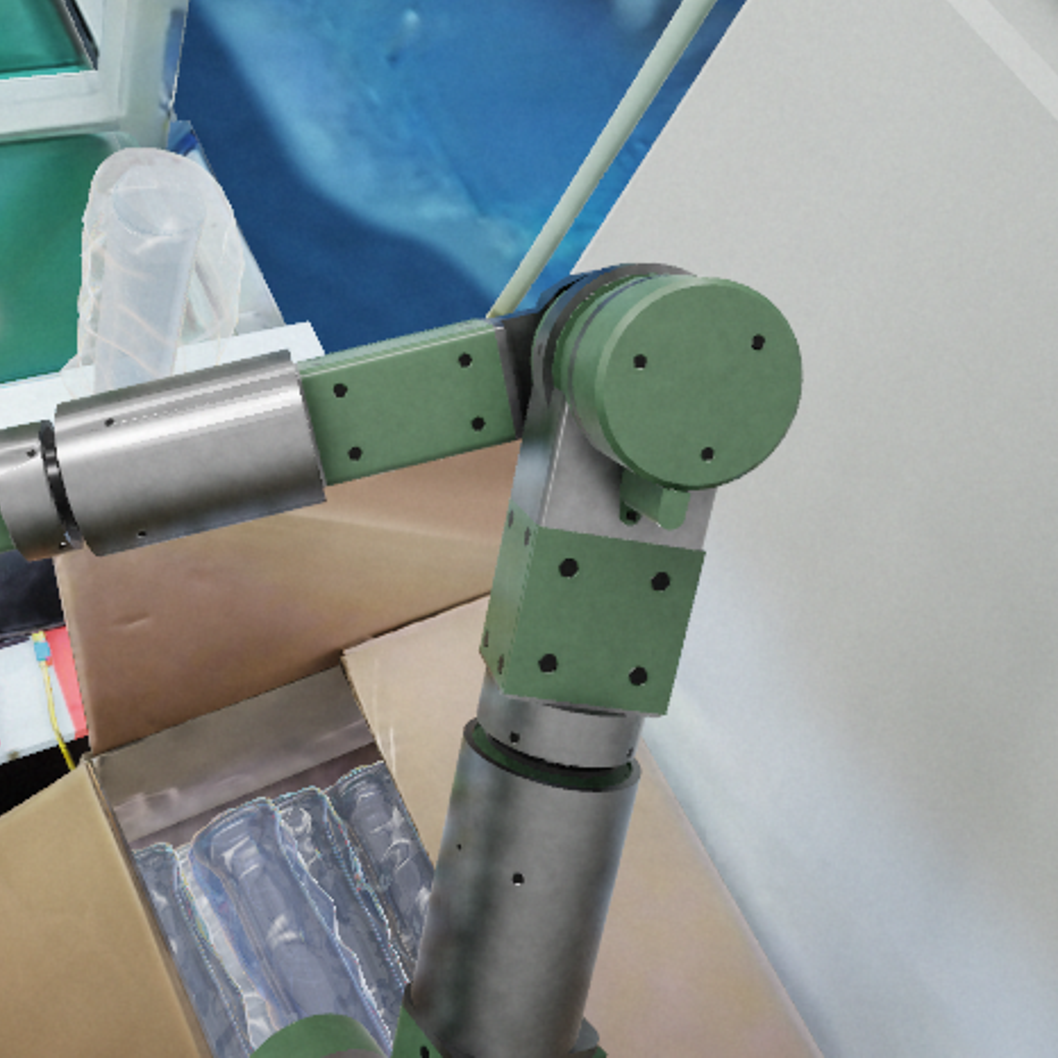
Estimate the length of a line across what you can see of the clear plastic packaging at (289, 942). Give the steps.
Real size ≈ 8.5 cm
Edges: (240, 968), (335, 919)
Size in pixels = √((335 - 240)² + (968 - 919)²) = 107 px
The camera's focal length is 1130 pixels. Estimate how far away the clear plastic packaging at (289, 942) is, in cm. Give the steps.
Depth = focal length · real size / size in pixels = 1130 · 8.5 / 107 = 89.8 cm
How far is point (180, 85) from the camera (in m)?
2.341
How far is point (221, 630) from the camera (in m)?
0.717
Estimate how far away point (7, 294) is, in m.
1.125
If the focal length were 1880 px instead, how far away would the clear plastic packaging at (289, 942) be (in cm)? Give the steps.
Depth = focal length · real size / size in pixels = 1880 · 8.5 / 107 = 149.3 cm
